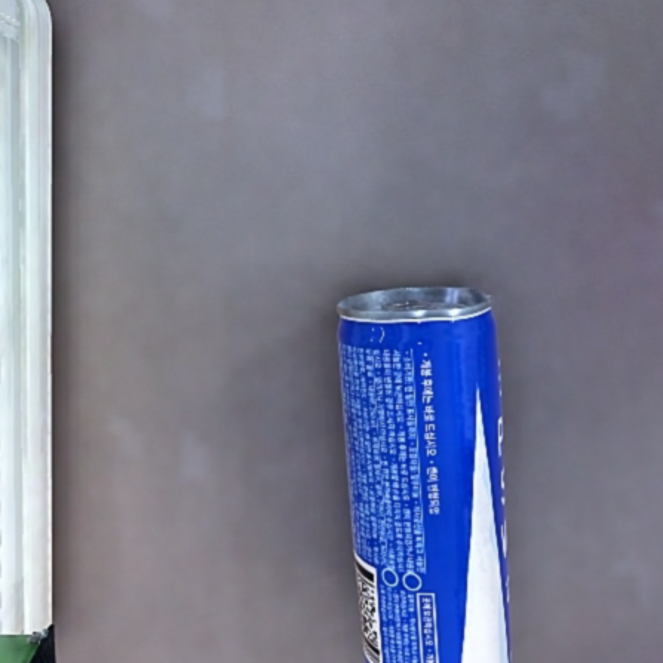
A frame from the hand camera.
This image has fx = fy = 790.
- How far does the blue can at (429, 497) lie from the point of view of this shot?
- 24.5 centimetres
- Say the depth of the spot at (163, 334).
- 28.7 centimetres
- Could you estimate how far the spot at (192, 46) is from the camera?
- 26.8 centimetres
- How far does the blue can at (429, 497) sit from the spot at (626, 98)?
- 15.2 centimetres
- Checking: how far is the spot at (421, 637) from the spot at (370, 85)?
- 18.4 centimetres
